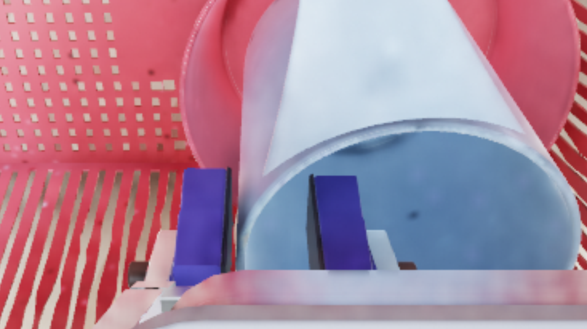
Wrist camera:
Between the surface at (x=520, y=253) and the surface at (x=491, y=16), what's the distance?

I get 91 millimeters.

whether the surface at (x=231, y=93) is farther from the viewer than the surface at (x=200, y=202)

Yep.

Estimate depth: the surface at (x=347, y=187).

Looks like 155 millimeters.

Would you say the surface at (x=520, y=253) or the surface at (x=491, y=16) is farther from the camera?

I think the surface at (x=491, y=16).

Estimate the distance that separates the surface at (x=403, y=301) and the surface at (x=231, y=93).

Close to 170 millimeters.

